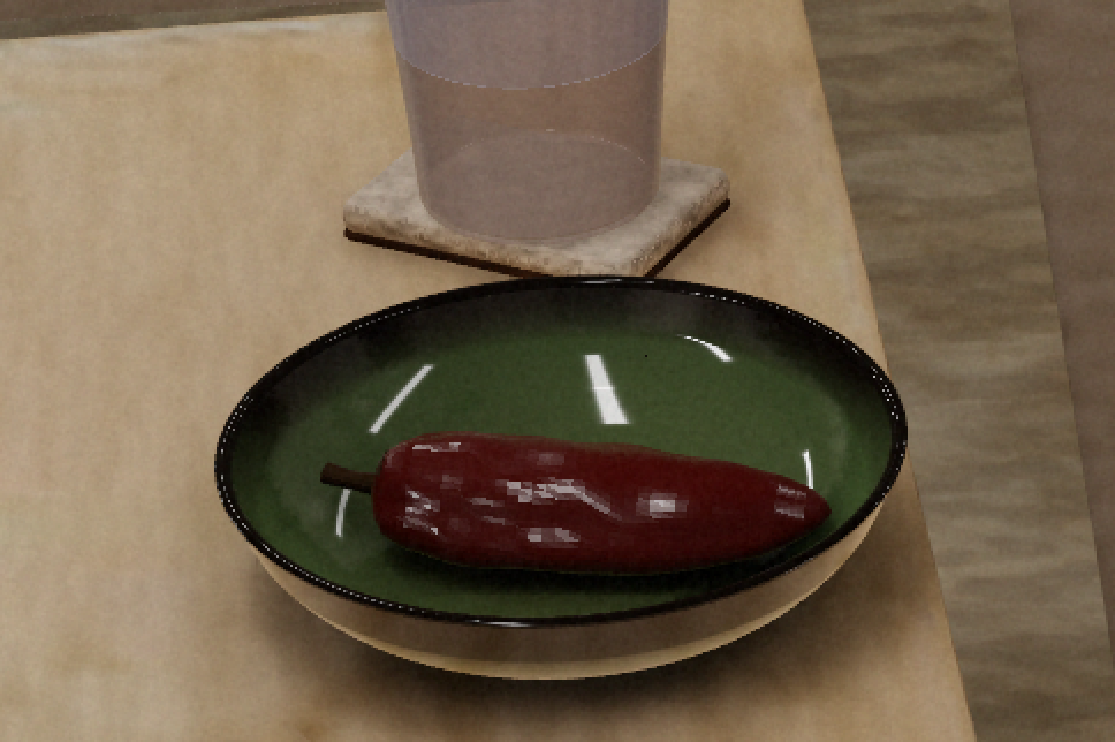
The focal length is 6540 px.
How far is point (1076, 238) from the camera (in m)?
2.980
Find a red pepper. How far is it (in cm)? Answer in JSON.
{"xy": [494, 491], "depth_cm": 187.0}
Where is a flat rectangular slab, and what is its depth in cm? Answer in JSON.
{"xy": [408, 220], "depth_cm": 206.6}
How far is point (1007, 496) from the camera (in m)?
2.774
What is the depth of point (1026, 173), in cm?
303.0
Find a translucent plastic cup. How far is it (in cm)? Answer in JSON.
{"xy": [521, 144], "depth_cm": 202.6}
